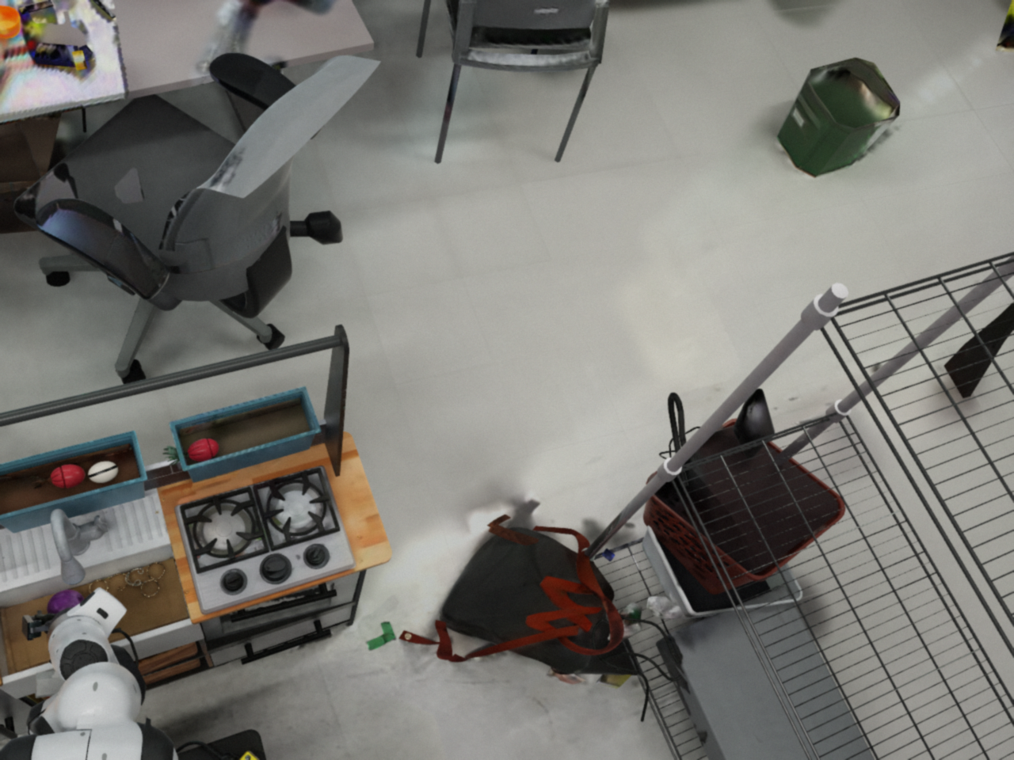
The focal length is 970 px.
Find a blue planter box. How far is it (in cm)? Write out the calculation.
Position in the image: (280, 419)
Opposite edges: (177, 453), (315, 413)
Apparent size = sqrt((315 - 177)**2 + (453 - 413)**2) = 144 px
True size ~ 25.9 cm
Distance = focal length * true size / apparent size = 970 * 25.9 / 144 = 174.5 cm
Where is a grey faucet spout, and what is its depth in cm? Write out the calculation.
Position in the image: (73, 567)
Opposite edges: (60, 509), (75, 584)
Apparent size = sqrt((75 - 60)**2 + (584 - 509)**2) = 76 px
True size ~ 13.3 cm
Distance = focal length * true size / apparent size = 970 * 13.3 / 76 = 169.8 cm
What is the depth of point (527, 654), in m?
2.368
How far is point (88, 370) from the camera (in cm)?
258.8
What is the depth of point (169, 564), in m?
1.941
